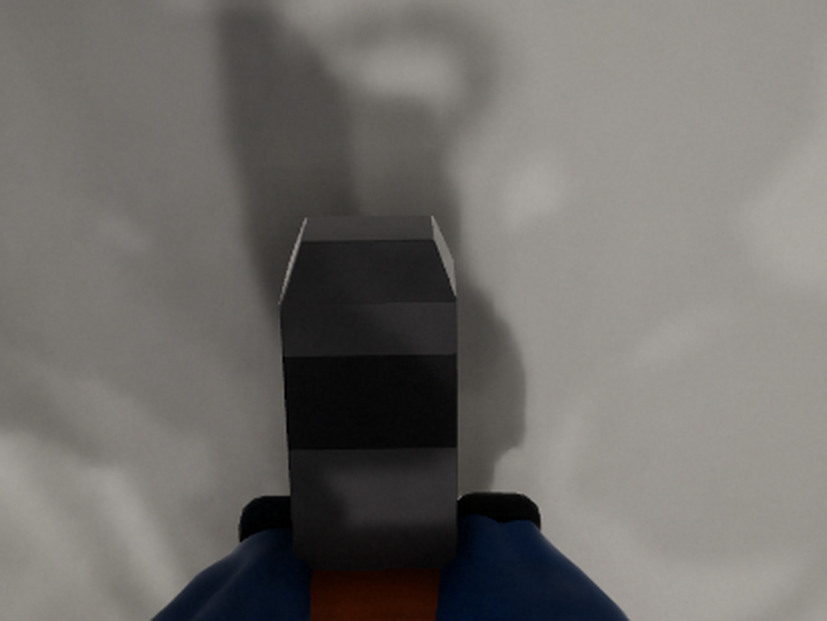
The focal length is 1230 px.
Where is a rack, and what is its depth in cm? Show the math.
Pixel: (358, 456)
Opposite edges: (288, 466), (457, 466)
Size in pixels = 457 - 288 = 169 px
Real size: about 1.8 cm
Depth = focal length * real size / size in pixels = 1230 * 1.8 / 169 = 13.1 cm
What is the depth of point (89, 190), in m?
0.152
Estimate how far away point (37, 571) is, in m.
0.172
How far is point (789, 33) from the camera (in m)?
0.145
